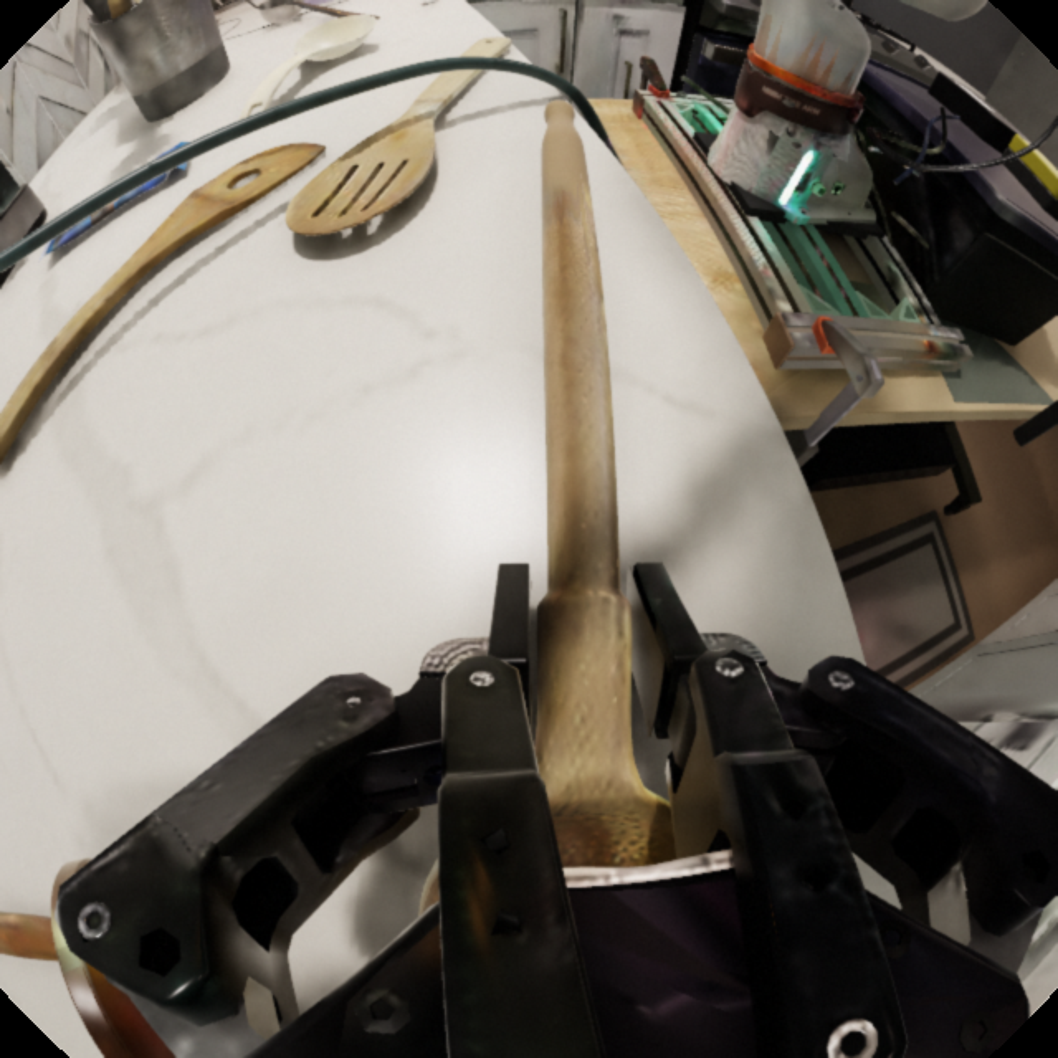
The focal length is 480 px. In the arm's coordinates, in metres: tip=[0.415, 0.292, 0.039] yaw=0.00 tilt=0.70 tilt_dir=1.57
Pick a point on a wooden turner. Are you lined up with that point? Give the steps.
Wooden turner: at (225, 204)
Going straight down, the gripper lands at: (572, 605)
Gap right in the picture ≈ -0.167 m
Gap up in the picture ≈ 0.193 m
Picture right, in the arm's axes = (cos(yaw), sin(yaw)) = (cos(0.00), sin(0.00)) = (1.000, 0.000)
Picture up, in the arm's axes = (-sin(yaw), cos(yaw)) = (0.000, 1.000)
Move = gap right × picture right + gap up × picture up = -0.167 × (1.000, 0.000) + 0.193 × (0.000, 1.000) = (-0.167, 0.193) m
New position = tip + move = (0.415, 0.292) + (-0.167, 0.193) = (0.248, 0.485) m
Distance to move = √((-0.167)² + 0.193²) = 0.255 m
Lined up (within 0.02 m)? 0.255 ≥ 0.02, so no
